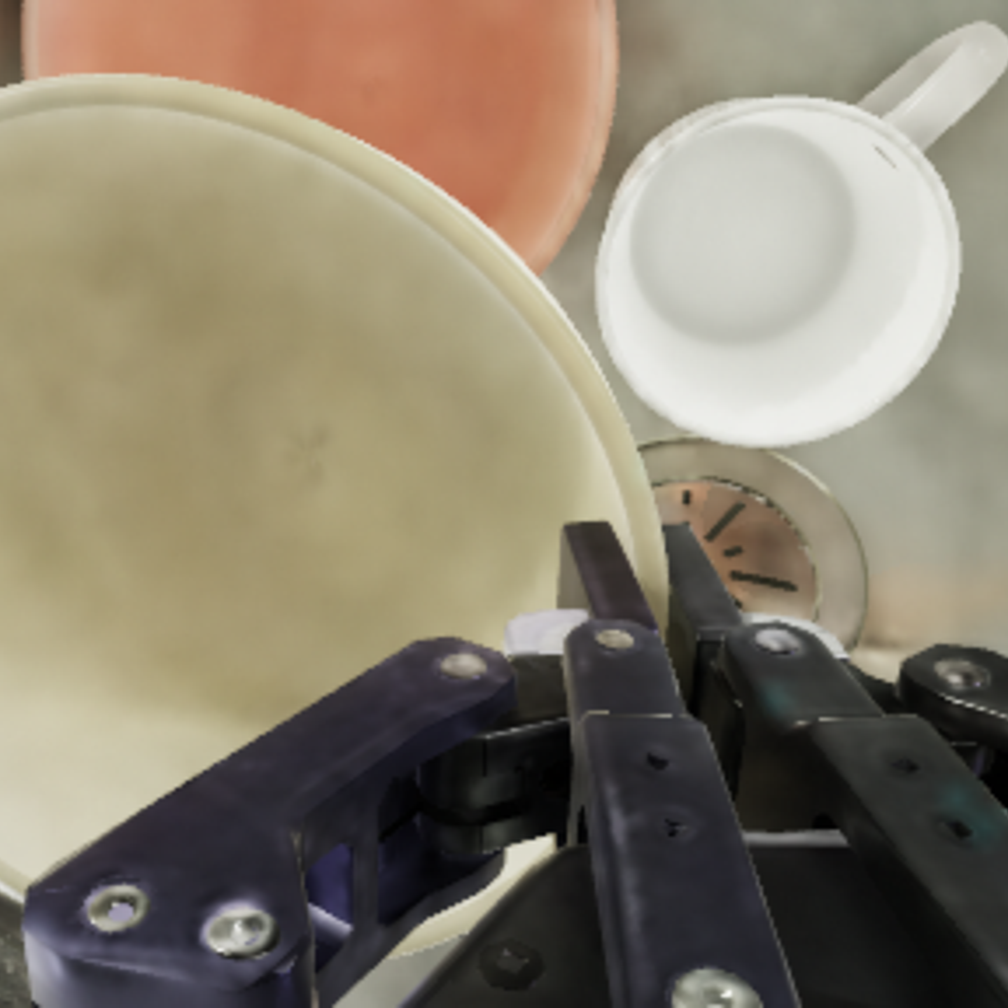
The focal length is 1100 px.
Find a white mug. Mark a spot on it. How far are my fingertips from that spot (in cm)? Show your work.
Where the fingertips would meet: at (622, 584), depth: about 17.2 cm
White mug: at (796, 330), depth: about 32.3 cm
Forward = object depth - fingertip depth = 32.3 - 17.2 = 15.1 cm
Right of the fingertips: about 8.3 cm
Down from the fingertips: about -6.4 cm
Distance = sqrt(forward^2 + right^2 + down^2) = sqrt(15.1^2 + 8.3^2 + (-6.4)^2) = 18.4 cm
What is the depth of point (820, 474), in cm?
35.6
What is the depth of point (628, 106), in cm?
32.6
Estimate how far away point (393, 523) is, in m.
0.234
